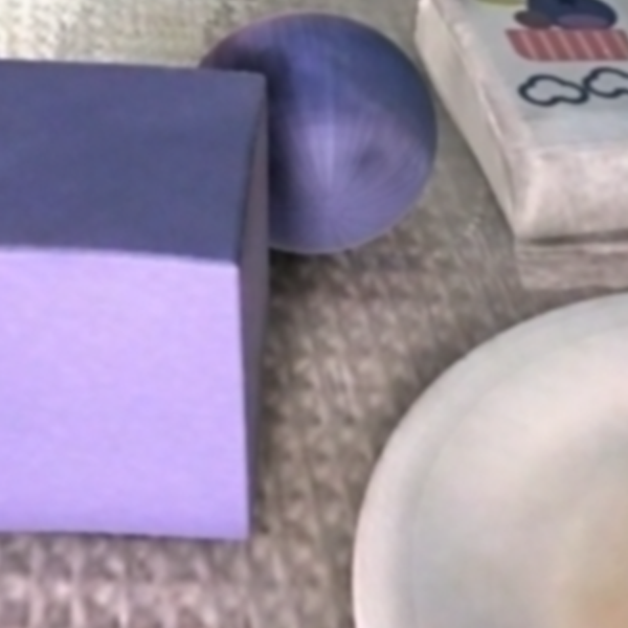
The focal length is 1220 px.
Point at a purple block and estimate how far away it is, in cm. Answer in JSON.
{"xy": [76, 260], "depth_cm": 19.4}
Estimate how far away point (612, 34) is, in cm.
36.6
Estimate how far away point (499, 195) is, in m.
0.335
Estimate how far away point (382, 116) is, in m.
0.279
